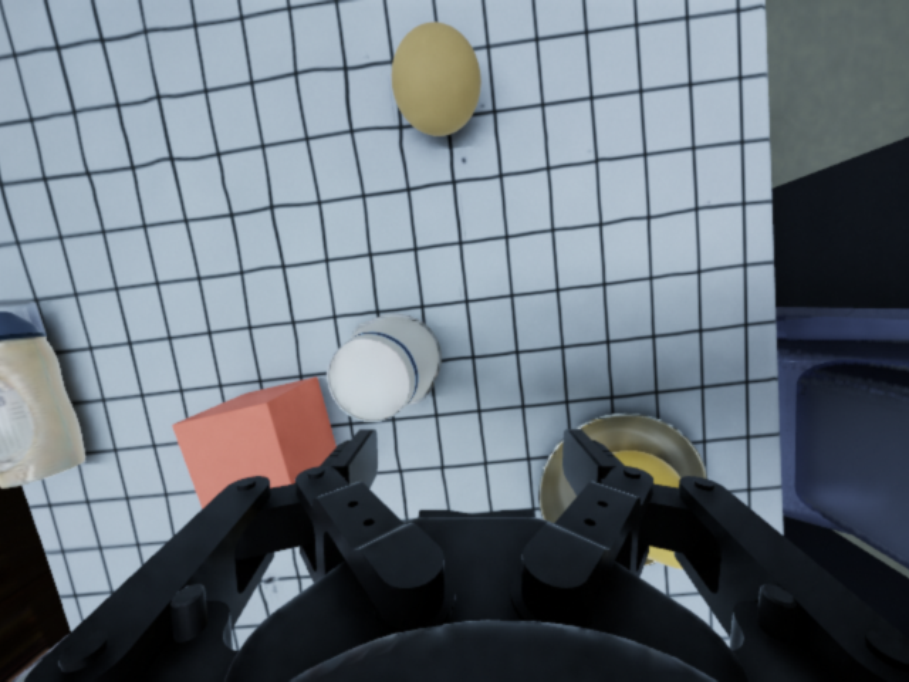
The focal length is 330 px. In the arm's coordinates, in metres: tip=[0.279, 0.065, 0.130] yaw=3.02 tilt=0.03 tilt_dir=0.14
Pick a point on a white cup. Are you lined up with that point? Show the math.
White cup: at (389, 358)
Where the gripper would land: (470, 382)
Gap right in the image: about -0.048 m
Gap up in the image: about 0.033 m
Image right, in the arm's axes = (cos(yaw), sin(yaw)) = (cos(3.02), sin(3.02)) = (-0.993, 0.121)
Image up, in the arm's axes = (-sin(yaw), cos(yaw)) = (-0.121, -0.993)
Move = gap right * image right + gap up * image up = -0.048 * (-0.993, 0.121) + 0.033 * (-0.121, -0.993) = (0.044, -0.039) m
New position = tip + move = (0.279, 0.065) + (0.044, -0.039) = (0.323, 0.026) m
Length of the move = sqrt(0.044^2 + (-0.039)^2) = 0.059 m
Lined up (within 0.02 m)? 0.059 >= 0.02, so no
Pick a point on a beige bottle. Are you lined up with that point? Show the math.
Beige bottle: at (16, 399)
Where the gripper would land: (470, 382)
Gap right in the image: about -0.343 m
Gap up in the image: about -0.006 m
Image right, in the arm's axes = (cos(yaw), sin(yaw)) = (cos(3.02), sin(3.02)) = (-0.993, 0.121)
Image up, in the arm's axes = (-sin(yaw), cos(yaw)) = (-0.121, -0.993)
Move = gap right * image right + gap up * image up = -0.343 * (-0.993, 0.121) + (-0.006) * (-0.121, -0.993) = (0.341, -0.036) m
New position = tip + move = (0.279, 0.065) + (0.341, -0.036) = (0.620, 0.029) m
Length of the move = sqrt(0.341^2 + (-0.036)^2) = 0.343 m
Lined up (within 0.02 m)? 0.343 >= 0.02, so no
